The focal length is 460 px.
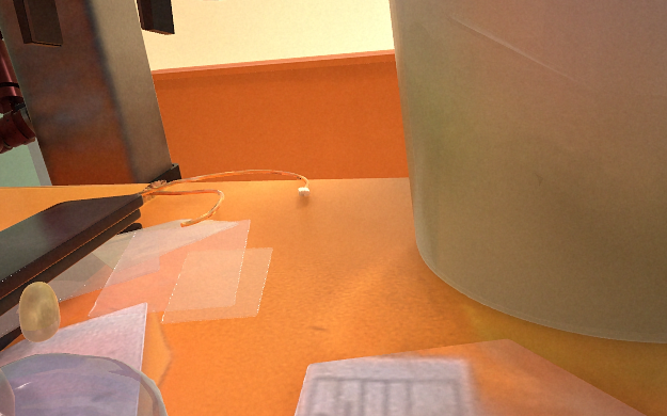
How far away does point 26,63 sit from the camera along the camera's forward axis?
0.66m

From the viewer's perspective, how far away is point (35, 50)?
65.3 cm

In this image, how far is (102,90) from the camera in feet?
2.19

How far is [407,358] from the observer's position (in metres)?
0.18

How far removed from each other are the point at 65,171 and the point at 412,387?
722 millimetres

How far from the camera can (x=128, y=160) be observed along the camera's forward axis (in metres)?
0.71

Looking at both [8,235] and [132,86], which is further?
[132,86]

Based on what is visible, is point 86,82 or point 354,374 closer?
point 354,374

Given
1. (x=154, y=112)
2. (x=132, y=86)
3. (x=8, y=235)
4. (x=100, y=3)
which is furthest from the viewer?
(x=154, y=112)

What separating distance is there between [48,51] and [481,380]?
726 mm

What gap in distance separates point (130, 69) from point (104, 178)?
176 millimetres

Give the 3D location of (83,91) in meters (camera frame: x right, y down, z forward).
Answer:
(-0.363, -0.170, 0.668)

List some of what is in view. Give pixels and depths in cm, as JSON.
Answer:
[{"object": "dark phone", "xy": [35, 252], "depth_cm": 27.1}, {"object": "clear plastic sheets", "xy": [157, 260], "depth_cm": 27.7}]

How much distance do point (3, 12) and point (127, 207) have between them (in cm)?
50.4

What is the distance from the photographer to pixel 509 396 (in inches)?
6.23

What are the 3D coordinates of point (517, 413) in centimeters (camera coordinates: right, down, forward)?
(6.1, 6.8, 15.1)

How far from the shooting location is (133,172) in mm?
718

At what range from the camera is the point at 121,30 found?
70.0 cm
